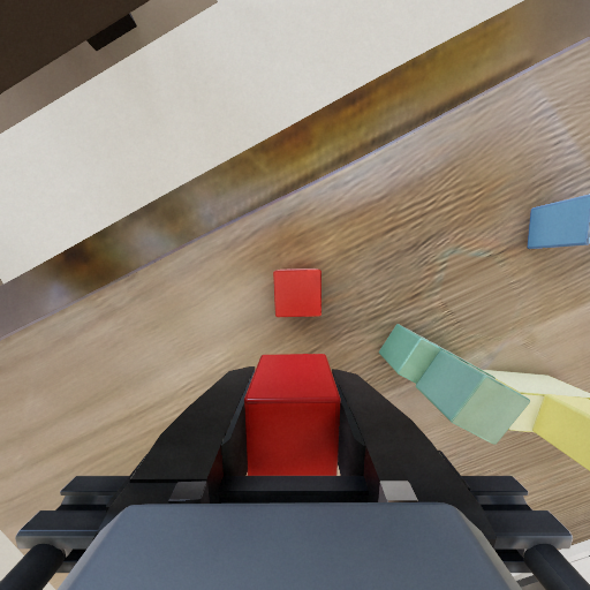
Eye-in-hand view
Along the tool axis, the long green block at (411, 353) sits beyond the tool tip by 1.5in.
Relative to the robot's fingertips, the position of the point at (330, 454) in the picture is lower.
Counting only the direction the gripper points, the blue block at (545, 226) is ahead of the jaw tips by 2.3in.
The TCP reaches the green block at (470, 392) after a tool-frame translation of 3.5in to the right, 0.3in down and 0.4in forward.
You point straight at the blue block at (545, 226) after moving 6.8in to the right and 3.2in up.
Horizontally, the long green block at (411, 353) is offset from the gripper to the right.
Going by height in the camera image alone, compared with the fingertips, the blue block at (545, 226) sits higher.
